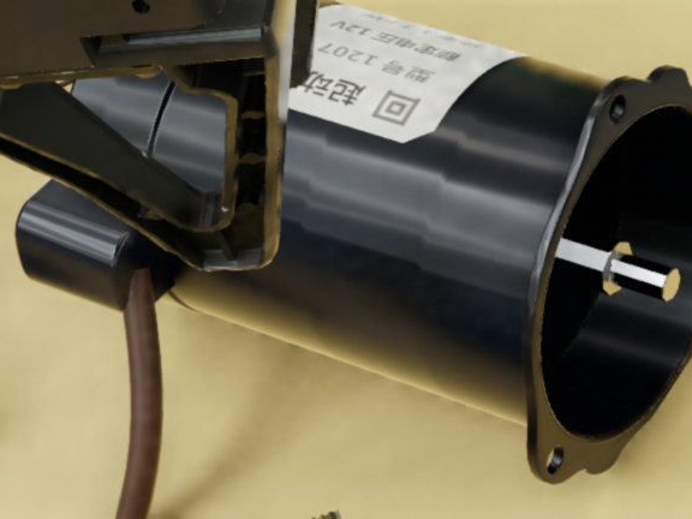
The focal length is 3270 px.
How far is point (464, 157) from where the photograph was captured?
0.56 metres

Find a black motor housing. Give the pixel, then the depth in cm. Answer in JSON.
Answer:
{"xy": [464, 267], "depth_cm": 55.2}

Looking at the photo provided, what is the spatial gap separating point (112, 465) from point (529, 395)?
0.330ft

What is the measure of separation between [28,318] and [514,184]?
13.6 centimetres

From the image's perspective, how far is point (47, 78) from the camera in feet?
1.50

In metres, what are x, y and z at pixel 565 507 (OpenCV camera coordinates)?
(0.039, 0.044, 0.581)

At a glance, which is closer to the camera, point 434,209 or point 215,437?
point 434,209

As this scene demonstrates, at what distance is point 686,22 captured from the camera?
65.1cm

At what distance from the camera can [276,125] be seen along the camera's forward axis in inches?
18.65

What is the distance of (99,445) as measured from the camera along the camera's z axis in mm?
621

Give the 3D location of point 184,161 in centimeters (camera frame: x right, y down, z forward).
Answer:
(-2.9, -1.7, 58.4)

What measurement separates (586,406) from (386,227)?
56 millimetres

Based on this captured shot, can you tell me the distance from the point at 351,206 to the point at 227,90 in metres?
0.10

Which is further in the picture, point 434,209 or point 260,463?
point 260,463

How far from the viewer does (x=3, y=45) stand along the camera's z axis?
0.44m

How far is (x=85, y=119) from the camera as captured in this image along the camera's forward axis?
0.50 meters

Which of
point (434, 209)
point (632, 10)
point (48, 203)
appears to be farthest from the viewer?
point (632, 10)

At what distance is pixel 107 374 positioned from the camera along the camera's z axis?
0.63 m
